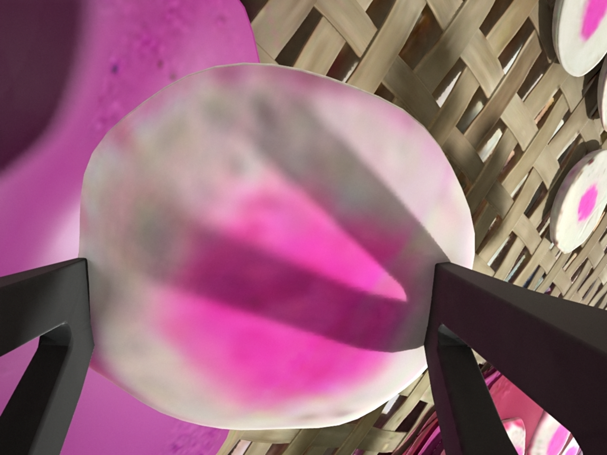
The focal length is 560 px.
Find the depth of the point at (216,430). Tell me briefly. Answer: 277 millimetres, roughly.
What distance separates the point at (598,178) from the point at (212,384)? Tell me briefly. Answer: Somewhere around 406 millimetres.
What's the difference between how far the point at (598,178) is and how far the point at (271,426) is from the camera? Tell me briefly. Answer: Estimated 305 millimetres.
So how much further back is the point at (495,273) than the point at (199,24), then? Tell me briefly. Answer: Around 222 millimetres, I think.
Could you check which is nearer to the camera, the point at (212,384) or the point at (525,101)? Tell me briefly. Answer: Should be the point at (212,384).
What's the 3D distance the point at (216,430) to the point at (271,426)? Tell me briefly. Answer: 169 millimetres
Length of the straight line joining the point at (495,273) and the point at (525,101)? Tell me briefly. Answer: It comes to 128 millimetres.
